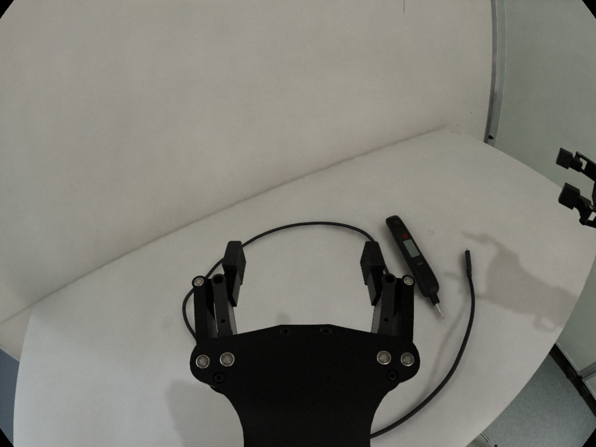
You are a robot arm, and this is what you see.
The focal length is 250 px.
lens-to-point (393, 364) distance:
80 millimeters
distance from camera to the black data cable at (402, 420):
156 millimeters
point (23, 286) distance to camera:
310 millimeters
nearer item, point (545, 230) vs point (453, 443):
Point (453, 443)
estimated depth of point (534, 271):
224 millimeters
